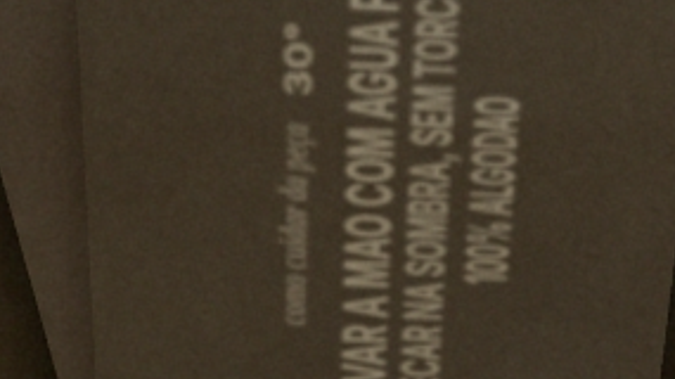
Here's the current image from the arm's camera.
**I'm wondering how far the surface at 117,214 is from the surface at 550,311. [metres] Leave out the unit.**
0.04

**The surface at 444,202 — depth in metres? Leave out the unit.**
0.13

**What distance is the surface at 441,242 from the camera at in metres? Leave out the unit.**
0.13

